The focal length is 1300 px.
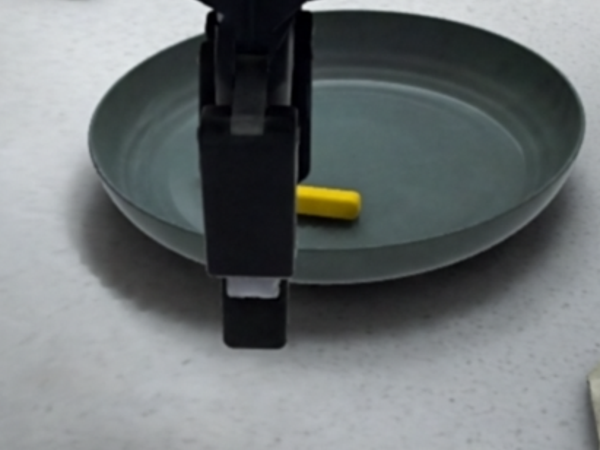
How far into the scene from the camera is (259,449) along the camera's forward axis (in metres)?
0.514

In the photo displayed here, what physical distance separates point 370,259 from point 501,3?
0.342 meters

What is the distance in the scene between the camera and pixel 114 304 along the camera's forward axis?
59.7 cm

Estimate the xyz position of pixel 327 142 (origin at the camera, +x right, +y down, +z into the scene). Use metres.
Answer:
(0.015, -0.044, 0.704)

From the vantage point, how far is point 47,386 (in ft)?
1.804

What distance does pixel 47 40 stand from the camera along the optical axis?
33.03 inches

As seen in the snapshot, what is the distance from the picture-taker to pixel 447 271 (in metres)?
0.609

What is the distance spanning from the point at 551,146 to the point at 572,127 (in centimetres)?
1.7

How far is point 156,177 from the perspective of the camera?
68.1cm

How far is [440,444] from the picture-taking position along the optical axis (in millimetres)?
513

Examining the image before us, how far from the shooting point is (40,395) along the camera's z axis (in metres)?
0.545

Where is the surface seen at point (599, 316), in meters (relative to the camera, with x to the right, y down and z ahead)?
(0.130, 0.040, 0.577)

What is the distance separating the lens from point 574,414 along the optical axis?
1.722 ft

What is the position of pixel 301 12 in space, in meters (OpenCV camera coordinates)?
(0.000, -0.068, 0.421)
